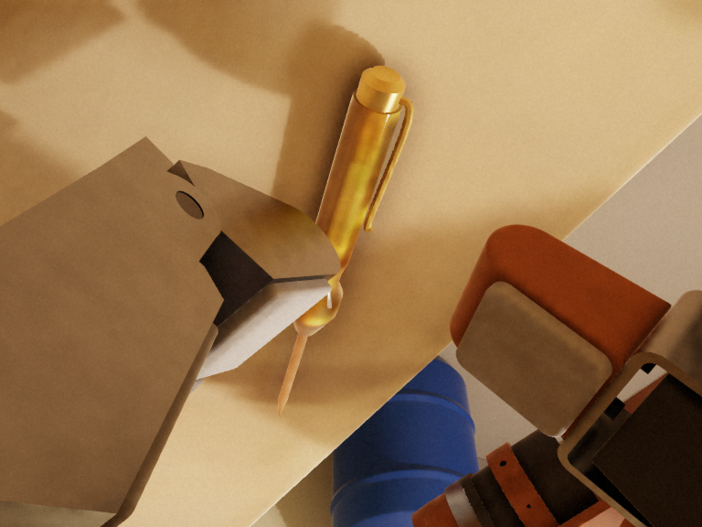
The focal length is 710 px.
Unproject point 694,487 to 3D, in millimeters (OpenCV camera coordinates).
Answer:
(54, 35, 112)

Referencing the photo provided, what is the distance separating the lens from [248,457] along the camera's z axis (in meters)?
0.253

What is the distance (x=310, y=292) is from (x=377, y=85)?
0.152 feet

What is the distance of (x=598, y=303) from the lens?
12.0 cm

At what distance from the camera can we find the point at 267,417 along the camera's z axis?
0.235m

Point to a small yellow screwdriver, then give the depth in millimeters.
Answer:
(375, 107), 141 millimeters

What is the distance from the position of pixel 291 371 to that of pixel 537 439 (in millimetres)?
313

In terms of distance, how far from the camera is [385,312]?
0.199 m

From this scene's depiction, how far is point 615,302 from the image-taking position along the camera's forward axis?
0.121 m

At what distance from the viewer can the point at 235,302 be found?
4.26 inches

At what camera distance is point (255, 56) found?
0.472 ft

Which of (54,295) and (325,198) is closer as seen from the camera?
(54,295)

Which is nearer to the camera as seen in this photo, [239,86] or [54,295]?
[54,295]

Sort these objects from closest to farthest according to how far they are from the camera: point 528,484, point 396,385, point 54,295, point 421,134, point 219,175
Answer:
point 54,295
point 219,175
point 421,134
point 396,385
point 528,484

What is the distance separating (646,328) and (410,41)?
7.1 cm

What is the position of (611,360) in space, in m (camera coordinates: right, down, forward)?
(0.042, 0.015, 0.113)

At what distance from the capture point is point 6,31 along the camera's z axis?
0.139 metres

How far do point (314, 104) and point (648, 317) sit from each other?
0.259 ft
